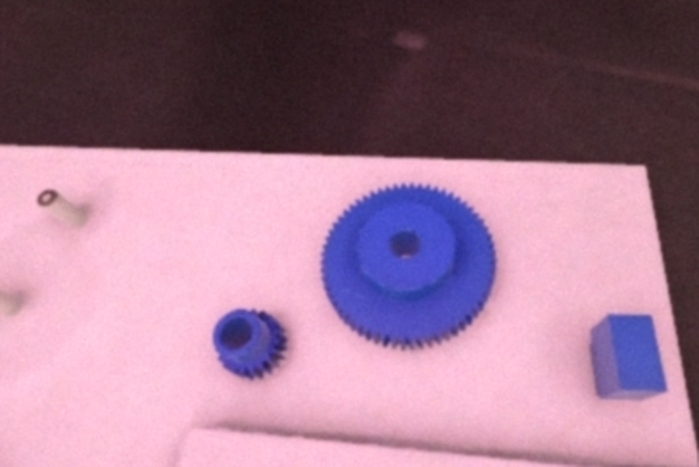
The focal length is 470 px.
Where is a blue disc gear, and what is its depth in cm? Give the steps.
Position in the image: (360, 250)
Edge pixels: (323, 245), (491, 287)
Span in pixels = √((491 − 323)² + (287 − 245)²) = 173 px
Physical span ≈ 6.1 cm
Distance from the camera = focal length × physical span ÷ span in pixels = 470 × 6.1 ÷ 173 = 16.6 cm
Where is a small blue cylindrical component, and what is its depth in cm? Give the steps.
Position in the image: (269, 339)
Edge pixels: (213, 344), (286, 344)
Span in pixels = 286 − 213 = 73 px
Physical span ≈ 2.3 cm
Distance from the camera = focal length × physical span ÷ span in pixels = 470 × 2.3 ÷ 73 = 14.8 cm
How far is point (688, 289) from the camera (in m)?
0.169
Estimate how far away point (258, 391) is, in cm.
15.7
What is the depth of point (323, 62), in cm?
23.8
